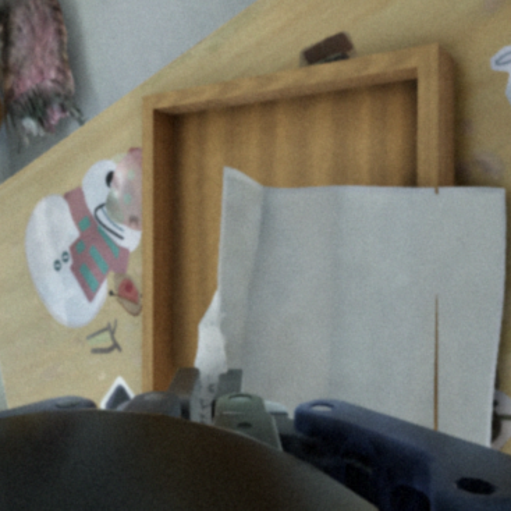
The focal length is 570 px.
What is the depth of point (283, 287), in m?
0.209
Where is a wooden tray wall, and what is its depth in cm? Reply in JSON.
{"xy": [442, 98], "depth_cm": 22.9}
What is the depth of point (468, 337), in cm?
22.7
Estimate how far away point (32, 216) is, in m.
0.408
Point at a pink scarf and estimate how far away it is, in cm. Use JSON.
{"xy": [34, 102], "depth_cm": 120.0}
